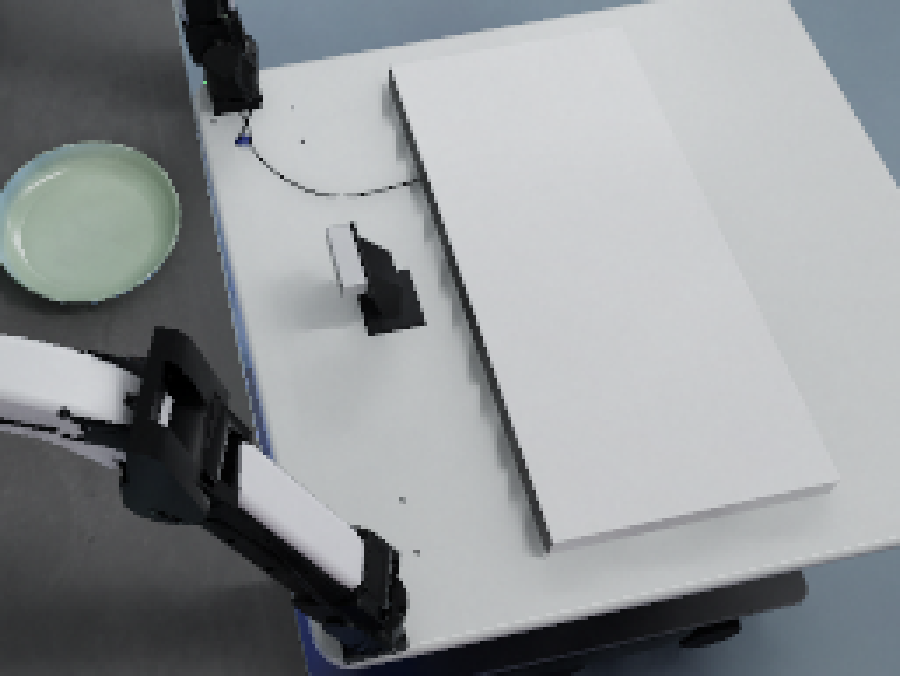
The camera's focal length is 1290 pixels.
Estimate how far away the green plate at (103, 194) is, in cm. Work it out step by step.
Physical size ≈ 19.5 cm
Edge pixels: (21, 285), (148, 157)
Apparent size = √((148 − 21)² + (285 − 157)²) = 180 px
Depth = focal length × physical size / apparent size = 1290 × 19.5 / 180 = 139.8 cm
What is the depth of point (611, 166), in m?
1.364
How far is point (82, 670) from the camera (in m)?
1.116
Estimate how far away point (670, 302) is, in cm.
127.1
